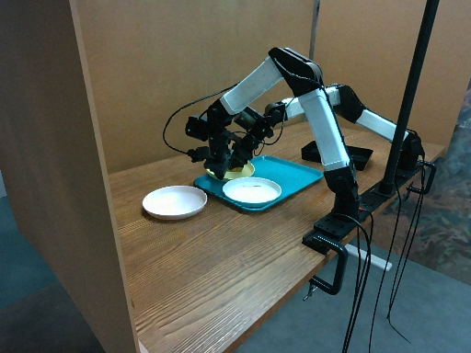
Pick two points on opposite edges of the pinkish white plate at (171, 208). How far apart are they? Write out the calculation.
Real size ≈ 18.2 cm
Opposite edges: (142, 202), (205, 202)
Apparent size = 205 - 142 = 63 px
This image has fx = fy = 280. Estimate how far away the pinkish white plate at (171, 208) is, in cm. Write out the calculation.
Distance = focal length × real size / apparent size = 280 × 18.2 / 63 = 80.9 cm
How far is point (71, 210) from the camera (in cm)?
43.6
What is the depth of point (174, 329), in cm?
46.4
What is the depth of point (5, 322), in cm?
131.0
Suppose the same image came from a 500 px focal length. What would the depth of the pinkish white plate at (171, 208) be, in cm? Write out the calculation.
Distance = focal length × real size / apparent size = 500 × 18.2 / 63 = 144.4 cm
